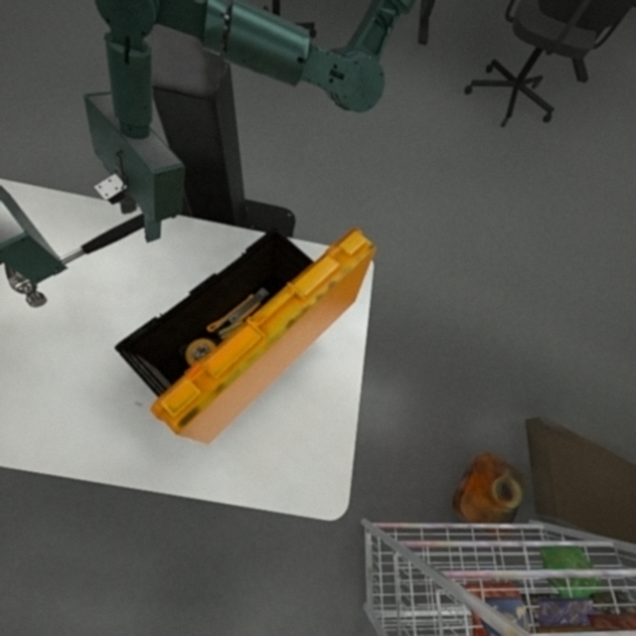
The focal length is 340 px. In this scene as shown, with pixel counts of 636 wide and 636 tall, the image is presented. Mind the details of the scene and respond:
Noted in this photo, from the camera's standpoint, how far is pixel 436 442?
1.428 metres

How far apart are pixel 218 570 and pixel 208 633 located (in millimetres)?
168

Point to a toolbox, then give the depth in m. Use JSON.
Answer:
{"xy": [156, 346], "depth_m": 0.622}

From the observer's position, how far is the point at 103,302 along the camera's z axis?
723mm

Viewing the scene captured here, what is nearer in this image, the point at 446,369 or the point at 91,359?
the point at 91,359

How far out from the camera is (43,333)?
682mm

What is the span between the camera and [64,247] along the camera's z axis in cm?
76.1

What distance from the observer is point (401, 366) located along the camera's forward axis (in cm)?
154.5

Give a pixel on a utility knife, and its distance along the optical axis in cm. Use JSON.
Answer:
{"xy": [239, 310], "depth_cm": 73.4}

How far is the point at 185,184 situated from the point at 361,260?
0.684 m

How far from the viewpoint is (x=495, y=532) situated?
1258 mm

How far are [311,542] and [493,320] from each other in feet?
4.269

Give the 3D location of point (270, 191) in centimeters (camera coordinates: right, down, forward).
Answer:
(-26.0, -69.8, 185.8)

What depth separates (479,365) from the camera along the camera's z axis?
1593 millimetres

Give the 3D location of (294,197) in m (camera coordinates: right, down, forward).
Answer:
(-0.129, -0.667, 1.861)

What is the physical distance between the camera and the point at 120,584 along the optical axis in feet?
3.684

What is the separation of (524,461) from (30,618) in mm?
1859

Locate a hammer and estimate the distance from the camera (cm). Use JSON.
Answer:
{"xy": [109, 237], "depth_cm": 58.2}

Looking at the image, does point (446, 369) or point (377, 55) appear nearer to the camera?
point (377, 55)
